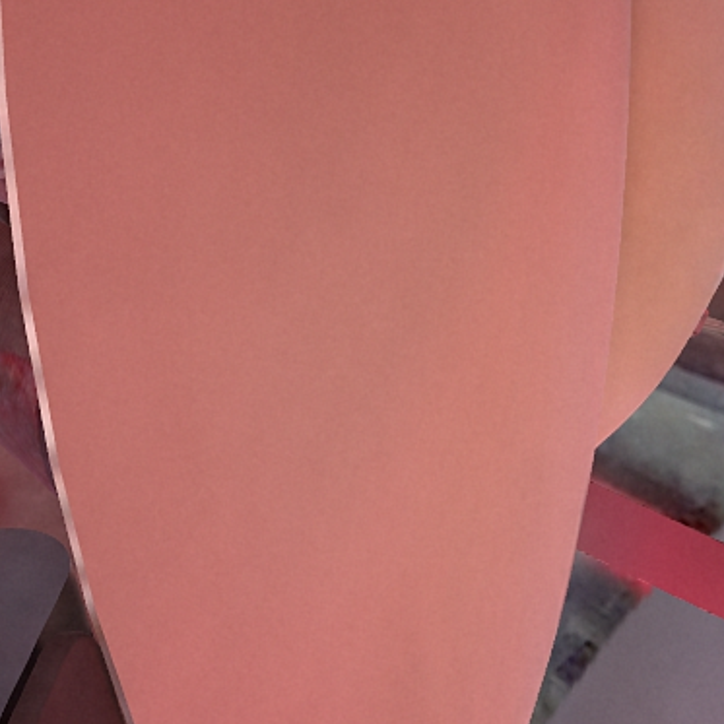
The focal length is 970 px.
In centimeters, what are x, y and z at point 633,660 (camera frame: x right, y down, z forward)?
(41.5, 45.7, 142.6)

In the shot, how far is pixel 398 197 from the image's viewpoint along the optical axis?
17.6 cm

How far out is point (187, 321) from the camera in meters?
0.116

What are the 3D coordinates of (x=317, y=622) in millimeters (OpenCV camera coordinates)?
(-7, 42, 156)

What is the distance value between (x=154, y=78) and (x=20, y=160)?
22 millimetres

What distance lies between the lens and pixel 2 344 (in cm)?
77.1

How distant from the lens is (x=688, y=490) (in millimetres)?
1353

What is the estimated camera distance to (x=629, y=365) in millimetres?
495

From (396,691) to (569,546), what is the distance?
0.659 feet

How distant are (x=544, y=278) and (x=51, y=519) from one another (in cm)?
108.6

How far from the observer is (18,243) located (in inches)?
3.59

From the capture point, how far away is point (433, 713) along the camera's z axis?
0.221 meters

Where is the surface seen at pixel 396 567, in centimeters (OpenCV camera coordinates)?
(0.7, 4.1, 19.0)

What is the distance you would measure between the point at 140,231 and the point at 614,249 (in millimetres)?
351

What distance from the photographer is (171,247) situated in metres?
0.112

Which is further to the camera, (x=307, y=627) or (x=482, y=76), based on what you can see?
(x=482, y=76)

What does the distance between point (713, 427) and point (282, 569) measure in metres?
1.286

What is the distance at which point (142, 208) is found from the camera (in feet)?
0.351

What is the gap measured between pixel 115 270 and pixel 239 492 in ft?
0.126
